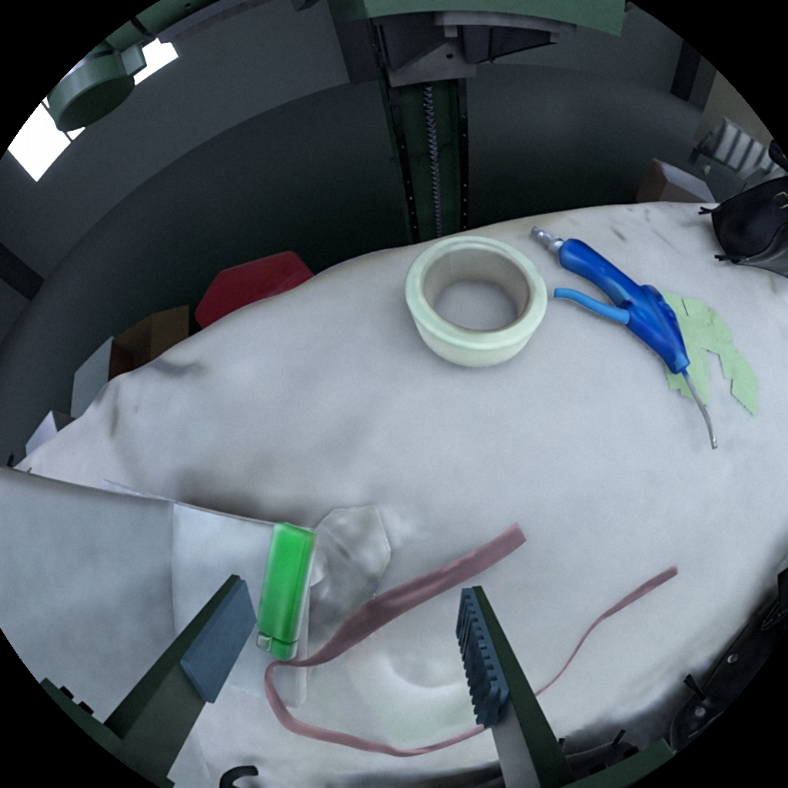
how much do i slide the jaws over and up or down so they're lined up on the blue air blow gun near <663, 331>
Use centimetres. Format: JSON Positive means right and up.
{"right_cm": 26.8, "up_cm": 13.0}

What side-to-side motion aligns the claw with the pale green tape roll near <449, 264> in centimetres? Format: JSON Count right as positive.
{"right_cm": 6.2}

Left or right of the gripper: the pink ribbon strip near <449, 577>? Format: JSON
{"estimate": "right"}

